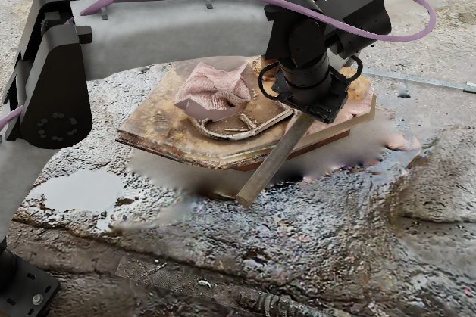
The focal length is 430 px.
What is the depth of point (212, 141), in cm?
64.5
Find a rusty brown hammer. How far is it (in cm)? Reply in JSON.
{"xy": [280, 156], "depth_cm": 59.6}
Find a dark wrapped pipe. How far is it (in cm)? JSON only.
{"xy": [260, 306], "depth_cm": 59.0}
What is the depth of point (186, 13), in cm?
38.7
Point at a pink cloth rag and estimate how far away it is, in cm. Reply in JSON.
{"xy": [213, 96], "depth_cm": 66.5}
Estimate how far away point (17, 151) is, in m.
0.42
